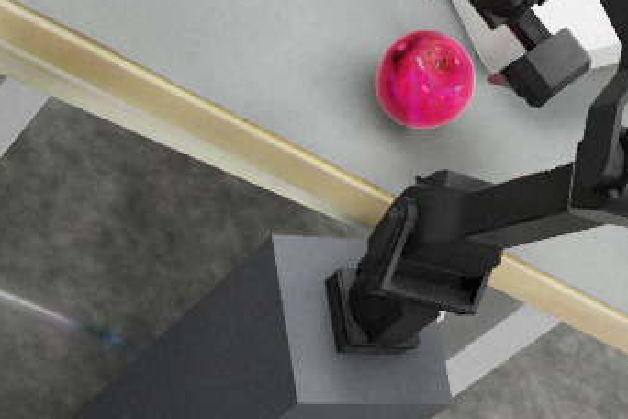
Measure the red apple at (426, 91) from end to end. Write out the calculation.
Actual span ≈ 8.2 cm
Edges: (426, 29), (426, 128)
Span in pixels = 128 − 29 = 99 px
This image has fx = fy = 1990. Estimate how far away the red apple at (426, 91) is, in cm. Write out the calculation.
Distance = focal length × actual span / span in pixels = 1990 × 8.2 / 99 = 164.8 cm
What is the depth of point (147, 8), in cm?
159.9
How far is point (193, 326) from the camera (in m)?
1.660
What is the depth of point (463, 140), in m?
1.726
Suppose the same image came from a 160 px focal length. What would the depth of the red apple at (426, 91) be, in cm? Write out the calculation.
Distance = focal length × actual span / span in pixels = 160 × 8.2 / 99 = 13.3 cm
